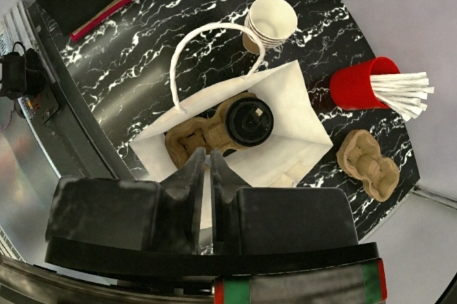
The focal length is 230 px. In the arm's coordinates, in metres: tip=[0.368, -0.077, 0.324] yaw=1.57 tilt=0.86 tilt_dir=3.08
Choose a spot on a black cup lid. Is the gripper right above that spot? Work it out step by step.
Black cup lid: pixel (242, 119)
Where the gripper would land: (201, 129)
Offset right in the picture ≈ 0.068 m
Offset up in the picture ≈ 0.021 m
Picture right, in the arm's axes = (cos(yaw), sin(yaw)) = (cos(1.57), sin(1.57)) = (0.001, 1.000)
Picture up, in the arm's axes = (-sin(yaw), cos(yaw)) = (-1.000, 0.001)
Move = offset right * picture right + offset up * picture up = 0.068 * (0.001, 1.000) + 0.021 * (-1.000, 0.001) = (-0.021, 0.068) m
Target = tip + move = (0.368, -0.077) + (-0.021, 0.068) = (0.347, -0.009) m
Distance to move = sqrt((-0.021)^2 + 0.068^2) = 0.071 m
Lined up (within 0.02 m)? 0.071 >= 0.02, so no
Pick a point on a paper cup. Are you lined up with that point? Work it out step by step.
Paper cup: pixel (275, 26)
Where the gripper would land: (201, 129)
Offset right in the picture ≈ 0.144 m
Offset up in the picture ≈ 0.221 m
Picture right, in the arm's axes = (cos(yaw), sin(yaw)) = (cos(1.57), sin(1.57)) = (0.001, 1.000)
Picture up, in the arm's axes = (-sin(yaw), cos(yaw)) = (-1.000, 0.001)
Move = offset right * picture right + offset up * picture up = 0.144 * (0.001, 1.000) + 0.221 * (-1.000, 0.001) = (-0.221, 0.144) m
Target = tip + move = (0.368, -0.077) + (-0.221, 0.144) = (0.147, 0.067) m
Distance to move = sqrt((-0.221)^2 + 0.144^2) = 0.264 m
Lined up (within 0.02 m)? 0.264 >= 0.02, so no
